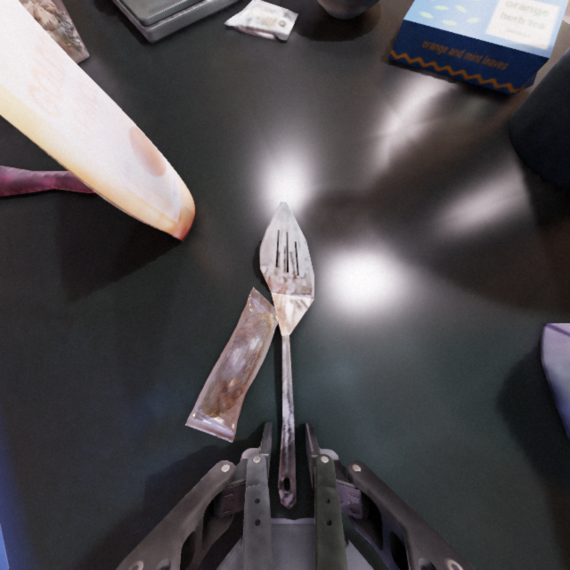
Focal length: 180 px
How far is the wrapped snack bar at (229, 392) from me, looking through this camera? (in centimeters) 15.3 centimeters.
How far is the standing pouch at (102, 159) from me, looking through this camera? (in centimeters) 11.2 centimeters.
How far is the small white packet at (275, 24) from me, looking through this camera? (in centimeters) 28.7 centimeters.
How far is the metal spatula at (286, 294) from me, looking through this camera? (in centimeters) 18.9 centimeters.
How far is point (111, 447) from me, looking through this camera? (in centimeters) 15.9 centimeters.
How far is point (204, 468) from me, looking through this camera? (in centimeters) 15.5 centimeters.
